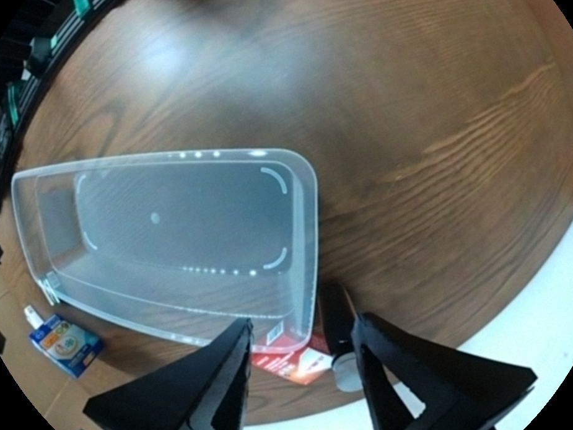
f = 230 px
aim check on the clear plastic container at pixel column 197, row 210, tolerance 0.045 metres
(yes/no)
no

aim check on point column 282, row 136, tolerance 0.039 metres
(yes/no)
no

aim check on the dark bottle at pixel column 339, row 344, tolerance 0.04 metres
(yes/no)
no

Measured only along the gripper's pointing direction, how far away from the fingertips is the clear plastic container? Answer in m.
0.125 metres

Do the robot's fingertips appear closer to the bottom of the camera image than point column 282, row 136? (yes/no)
yes

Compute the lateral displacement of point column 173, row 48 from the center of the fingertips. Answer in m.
left: 0.129 metres

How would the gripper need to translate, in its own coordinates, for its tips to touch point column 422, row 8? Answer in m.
right: 0.149 metres, up: 0.258 metres and forward: 0.128 metres

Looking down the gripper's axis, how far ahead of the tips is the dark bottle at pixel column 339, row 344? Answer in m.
0.044 metres

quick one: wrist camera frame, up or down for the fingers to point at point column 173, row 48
up

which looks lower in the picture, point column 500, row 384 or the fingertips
point column 500, row 384

